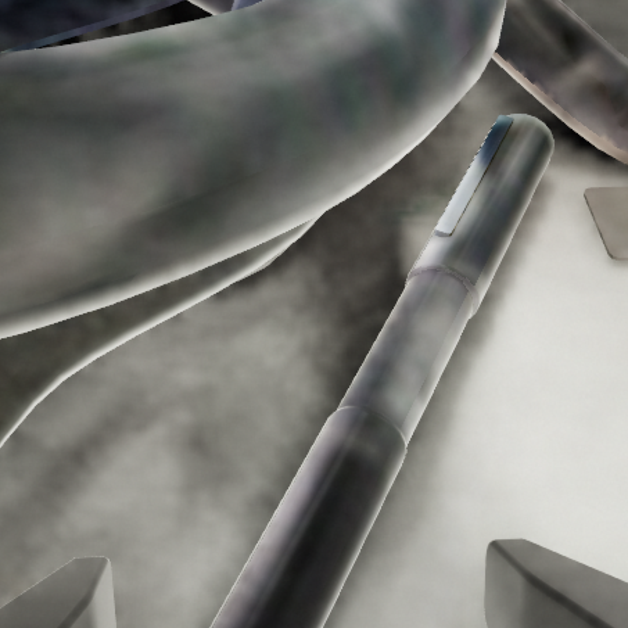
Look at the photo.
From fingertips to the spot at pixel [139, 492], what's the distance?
I'd put it at 4 centimetres.
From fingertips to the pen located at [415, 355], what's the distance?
I'd put it at 5 centimetres.
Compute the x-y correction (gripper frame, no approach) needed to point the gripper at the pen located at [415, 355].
It's 2 centimetres right and 2 centimetres up in the gripper's frame.
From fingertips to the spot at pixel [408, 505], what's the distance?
I'd put it at 3 centimetres.
